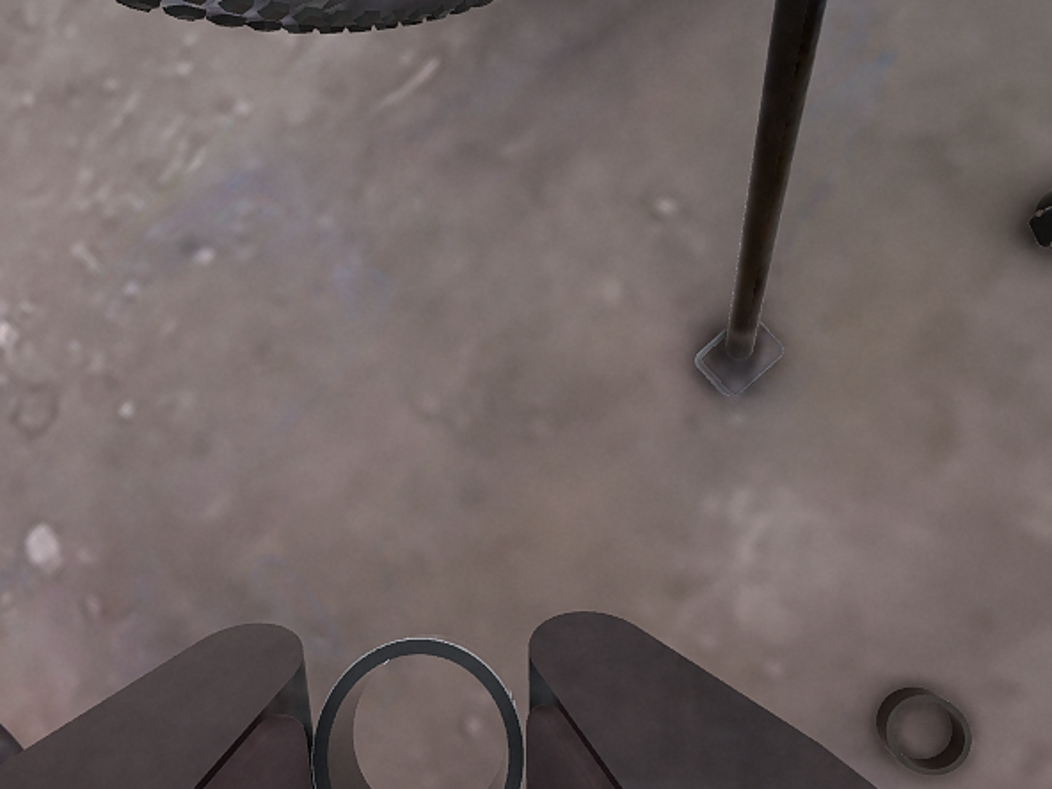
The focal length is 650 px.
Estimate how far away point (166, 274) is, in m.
0.34
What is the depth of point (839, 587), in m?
0.30
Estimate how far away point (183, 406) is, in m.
0.34
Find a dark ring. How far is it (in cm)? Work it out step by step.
Position in the image: (958, 745)
Opposite edges: (902, 763), (945, 698)
Size in the image = sqrt((945 - 902)^2 + (763 - 698)^2) = 78 px
True size ≈ 3.4 cm
Distance from the camera = focal length * true size / size in the image = 650 * 3.4 / 78 = 28.3 cm
